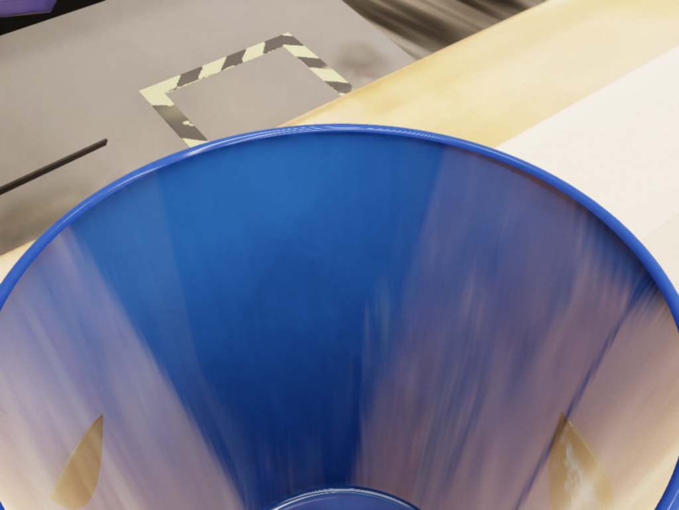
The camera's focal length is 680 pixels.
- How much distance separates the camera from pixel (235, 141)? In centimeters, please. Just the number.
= 10.7
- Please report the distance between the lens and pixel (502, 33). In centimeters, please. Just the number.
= 31.3
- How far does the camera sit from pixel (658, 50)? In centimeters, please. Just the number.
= 30.7
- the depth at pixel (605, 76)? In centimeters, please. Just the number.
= 29.4
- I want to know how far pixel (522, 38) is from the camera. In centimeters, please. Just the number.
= 31.1
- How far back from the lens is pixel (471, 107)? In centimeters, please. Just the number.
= 28.0
